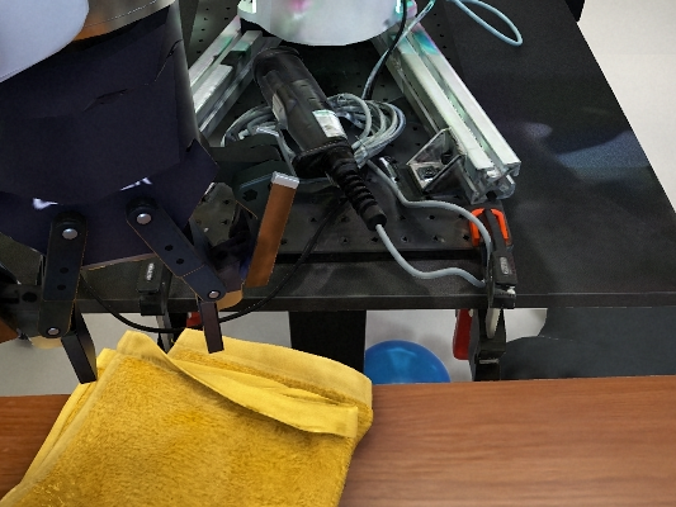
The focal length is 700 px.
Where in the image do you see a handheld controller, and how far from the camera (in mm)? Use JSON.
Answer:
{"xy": [316, 117], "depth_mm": 613}

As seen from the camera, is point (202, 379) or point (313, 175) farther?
point (313, 175)

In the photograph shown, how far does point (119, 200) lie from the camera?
0.24 meters

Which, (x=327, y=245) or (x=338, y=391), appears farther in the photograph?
(x=327, y=245)

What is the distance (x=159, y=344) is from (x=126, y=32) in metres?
0.42

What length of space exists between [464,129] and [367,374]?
0.67 meters

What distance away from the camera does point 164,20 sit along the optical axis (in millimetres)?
196

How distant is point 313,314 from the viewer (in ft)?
2.25

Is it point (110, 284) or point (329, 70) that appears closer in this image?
point (110, 284)

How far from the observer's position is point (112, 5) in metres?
0.17

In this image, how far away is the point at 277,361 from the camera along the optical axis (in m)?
0.43

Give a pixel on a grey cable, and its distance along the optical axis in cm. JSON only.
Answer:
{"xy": [343, 108], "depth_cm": 67.9}

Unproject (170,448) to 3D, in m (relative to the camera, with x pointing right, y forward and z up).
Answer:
(-0.093, 0.387, -0.108)

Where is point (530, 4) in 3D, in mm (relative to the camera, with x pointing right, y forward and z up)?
(243, 888, 315)

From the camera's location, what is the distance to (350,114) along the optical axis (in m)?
0.68

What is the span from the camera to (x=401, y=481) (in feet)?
1.31

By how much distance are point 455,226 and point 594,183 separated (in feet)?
0.51

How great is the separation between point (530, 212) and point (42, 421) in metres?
0.43

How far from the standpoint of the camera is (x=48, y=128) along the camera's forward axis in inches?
7.49
